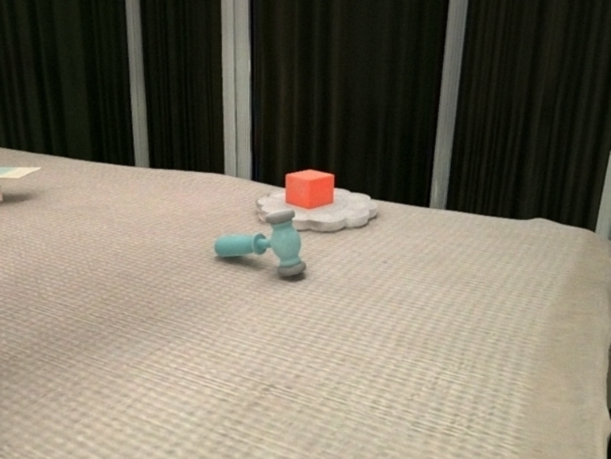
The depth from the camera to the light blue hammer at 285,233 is 25.4 inches.
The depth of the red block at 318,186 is 33.8 inches.
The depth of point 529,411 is 17.1 inches.
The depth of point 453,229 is 32.7 inches.
